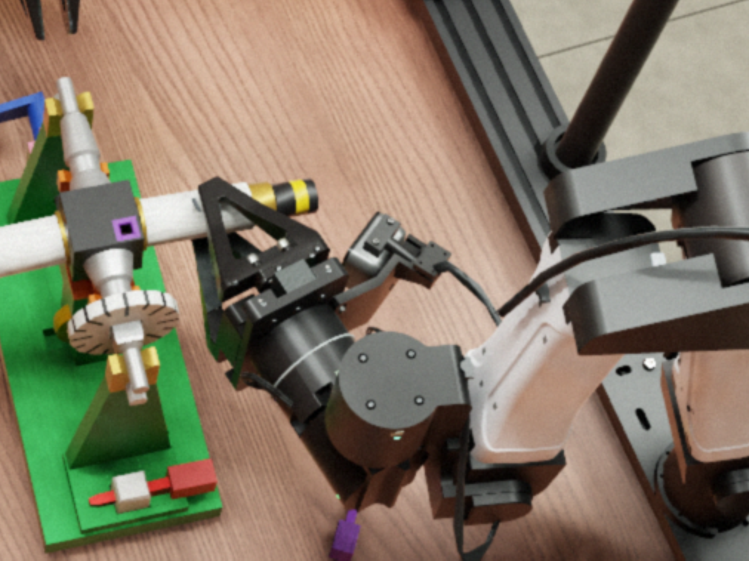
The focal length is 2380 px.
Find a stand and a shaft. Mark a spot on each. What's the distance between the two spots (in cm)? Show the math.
Stand: at (136, 444), depth ≈ 146.6 cm
Shaft: at (88, 213), depth ≈ 138.4 cm
Offset in the image plane ≈ 14.7 cm
Depth offset = 146.6 - 138.4 = 8.2 cm
Straight-line distance = sqrt(offset in the image plane^2 + depth offset^2) = sqrt(14.7^2 + 8.2^2) = 16.8 cm
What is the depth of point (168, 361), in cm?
152.5
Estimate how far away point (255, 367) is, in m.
1.378
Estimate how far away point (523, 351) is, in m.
1.245
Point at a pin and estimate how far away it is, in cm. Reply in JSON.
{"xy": [341, 542], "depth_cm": 148.7}
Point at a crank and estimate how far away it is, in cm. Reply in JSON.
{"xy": [8, 108], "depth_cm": 155.7}
